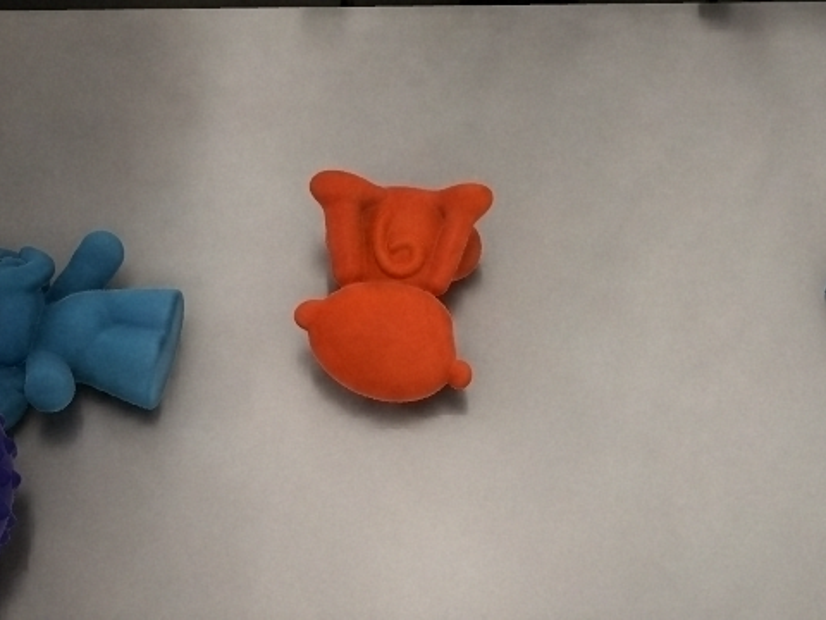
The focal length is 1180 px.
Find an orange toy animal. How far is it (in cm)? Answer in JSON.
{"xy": [394, 298], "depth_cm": 40.3}
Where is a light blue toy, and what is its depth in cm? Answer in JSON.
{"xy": [55, 341], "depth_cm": 40.1}
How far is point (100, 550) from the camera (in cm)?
38.6
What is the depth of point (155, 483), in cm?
40.0
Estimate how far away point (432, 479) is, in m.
0.406
